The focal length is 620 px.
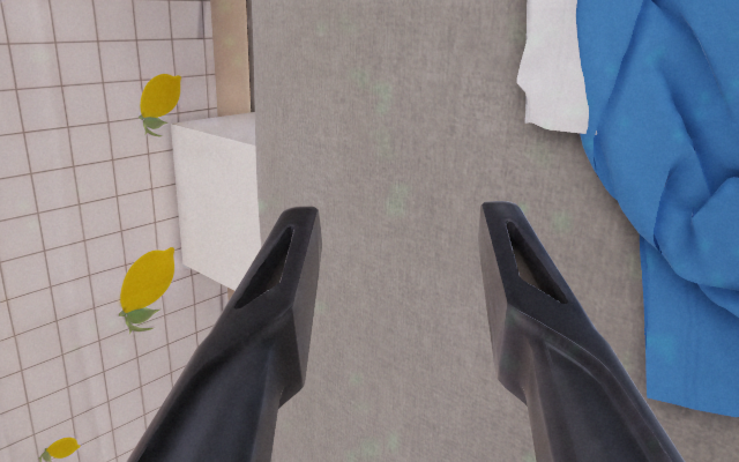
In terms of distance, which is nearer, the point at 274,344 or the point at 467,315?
the point at 274,344

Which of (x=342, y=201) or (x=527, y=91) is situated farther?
(x=342, y=201)

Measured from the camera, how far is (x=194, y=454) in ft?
0.20

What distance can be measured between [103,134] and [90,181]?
0.06 metres

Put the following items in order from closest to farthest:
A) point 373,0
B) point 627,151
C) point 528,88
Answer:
point 627,151, point 528,88, point 373,0

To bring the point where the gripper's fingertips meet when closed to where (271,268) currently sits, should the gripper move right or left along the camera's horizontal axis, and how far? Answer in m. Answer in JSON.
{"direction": "left", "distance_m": 0.020}

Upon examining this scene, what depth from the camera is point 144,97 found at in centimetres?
80.8

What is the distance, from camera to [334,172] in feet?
1.10

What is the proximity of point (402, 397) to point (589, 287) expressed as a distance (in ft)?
0.45

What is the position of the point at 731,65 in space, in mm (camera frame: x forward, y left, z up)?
(177, -103, 47)

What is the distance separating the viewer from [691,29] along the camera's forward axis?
7.35 inches

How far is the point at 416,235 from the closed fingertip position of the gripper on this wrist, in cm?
20.2

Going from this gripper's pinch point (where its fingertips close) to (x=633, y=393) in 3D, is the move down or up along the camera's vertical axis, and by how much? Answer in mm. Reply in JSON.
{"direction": "down", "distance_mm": 20}

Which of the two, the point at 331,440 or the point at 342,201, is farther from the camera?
the point at 331,440

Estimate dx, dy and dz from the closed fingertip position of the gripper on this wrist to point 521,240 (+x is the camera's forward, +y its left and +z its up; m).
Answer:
(-0.008, -0.016, -0.005)

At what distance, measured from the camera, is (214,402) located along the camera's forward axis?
67 millimetres

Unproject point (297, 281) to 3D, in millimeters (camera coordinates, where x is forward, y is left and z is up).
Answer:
(82, 10, -7)

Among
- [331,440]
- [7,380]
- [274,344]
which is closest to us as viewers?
[274,344]

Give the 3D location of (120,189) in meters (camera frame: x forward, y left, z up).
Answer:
(0.816, 0.328, 0.054)

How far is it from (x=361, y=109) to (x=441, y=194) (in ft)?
0.20

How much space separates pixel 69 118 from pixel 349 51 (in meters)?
0.56

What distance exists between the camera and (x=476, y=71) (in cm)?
25.1

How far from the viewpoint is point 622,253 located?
228mm

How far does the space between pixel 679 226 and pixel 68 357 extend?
0.81 m

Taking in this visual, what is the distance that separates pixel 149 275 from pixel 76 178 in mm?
177

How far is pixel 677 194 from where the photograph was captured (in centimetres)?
20.0

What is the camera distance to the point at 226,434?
0.209 ft
